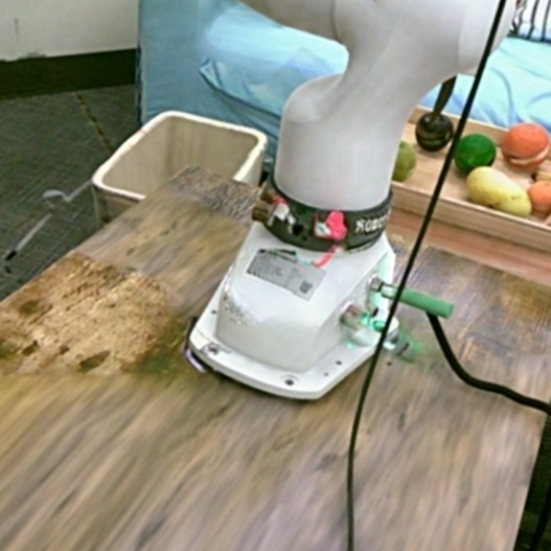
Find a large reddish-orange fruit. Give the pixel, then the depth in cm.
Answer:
(535, 139), 142.5 cm

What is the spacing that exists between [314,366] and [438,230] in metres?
0.51

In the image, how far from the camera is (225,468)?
2.488ft

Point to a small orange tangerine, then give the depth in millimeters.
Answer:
(538, 192), 1336 millimeters

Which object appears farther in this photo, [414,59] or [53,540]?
[414,59]

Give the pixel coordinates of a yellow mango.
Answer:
[502, 192]

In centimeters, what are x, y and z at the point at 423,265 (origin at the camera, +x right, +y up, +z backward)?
(16.9, 1.2, -105.4)

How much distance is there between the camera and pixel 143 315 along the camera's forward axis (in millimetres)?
915

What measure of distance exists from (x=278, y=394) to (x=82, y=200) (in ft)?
4.77

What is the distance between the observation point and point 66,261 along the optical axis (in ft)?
3.20

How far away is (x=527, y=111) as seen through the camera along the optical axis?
1.76 m

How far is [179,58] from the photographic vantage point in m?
1.96

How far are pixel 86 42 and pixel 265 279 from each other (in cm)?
195.8

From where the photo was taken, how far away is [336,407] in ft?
2.74

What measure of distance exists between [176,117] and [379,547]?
45.61 inches

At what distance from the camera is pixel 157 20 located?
1.93m

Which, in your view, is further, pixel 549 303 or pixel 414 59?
pixel 549 303

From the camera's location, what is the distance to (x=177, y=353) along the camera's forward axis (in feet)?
2.86

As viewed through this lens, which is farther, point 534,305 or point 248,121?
point 248,121

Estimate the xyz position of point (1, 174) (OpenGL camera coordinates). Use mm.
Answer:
(-676, 250, -2234)
